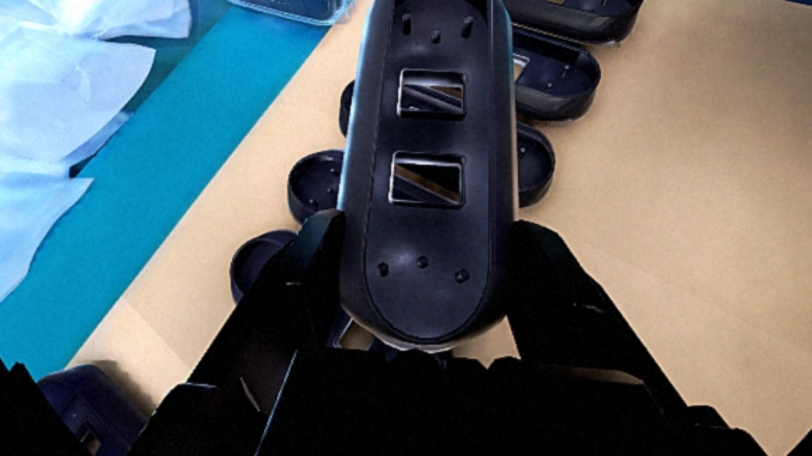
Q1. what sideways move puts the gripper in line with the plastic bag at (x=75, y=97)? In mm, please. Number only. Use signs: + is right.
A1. -312

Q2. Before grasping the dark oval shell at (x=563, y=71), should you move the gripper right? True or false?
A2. True.

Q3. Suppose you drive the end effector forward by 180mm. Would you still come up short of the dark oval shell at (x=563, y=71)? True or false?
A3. False.

